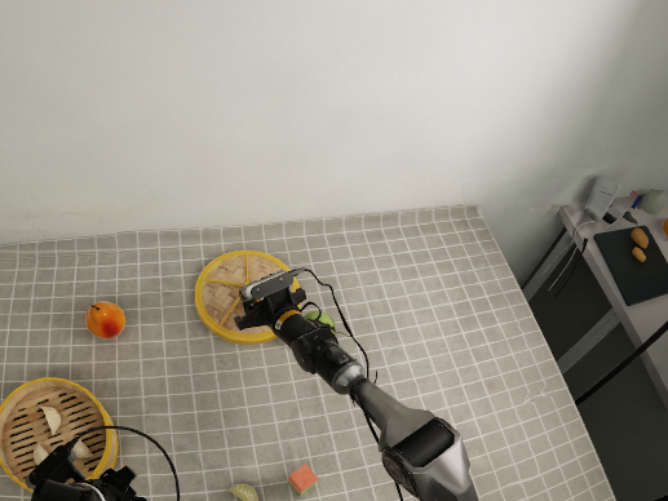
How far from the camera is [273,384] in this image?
0.965 metres

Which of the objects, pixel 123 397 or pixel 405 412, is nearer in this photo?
pixel 405 412

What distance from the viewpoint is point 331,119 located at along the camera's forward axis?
3.112 feet

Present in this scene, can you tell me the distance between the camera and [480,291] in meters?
1.170

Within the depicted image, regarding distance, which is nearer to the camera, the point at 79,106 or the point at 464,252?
the point at 79,106

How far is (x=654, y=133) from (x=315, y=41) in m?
1.069

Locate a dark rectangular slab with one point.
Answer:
[640,287]

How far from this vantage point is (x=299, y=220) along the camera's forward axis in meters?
1.173

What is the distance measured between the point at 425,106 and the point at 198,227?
0.555m

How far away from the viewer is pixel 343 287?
1124 mm

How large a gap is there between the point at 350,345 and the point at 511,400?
35.7cm

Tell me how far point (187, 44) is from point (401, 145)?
0.495m

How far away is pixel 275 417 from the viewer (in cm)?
92.5

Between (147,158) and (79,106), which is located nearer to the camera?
(79,106)

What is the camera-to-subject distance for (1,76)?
0.692 meters

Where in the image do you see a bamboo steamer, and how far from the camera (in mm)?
(49, 393), 832 mm

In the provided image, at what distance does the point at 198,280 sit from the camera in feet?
3.454

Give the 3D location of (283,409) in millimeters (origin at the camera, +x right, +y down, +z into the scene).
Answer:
(-91, 302, 936)

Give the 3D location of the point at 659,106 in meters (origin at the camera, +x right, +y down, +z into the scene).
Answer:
(0.895, -0.353, 1.170)
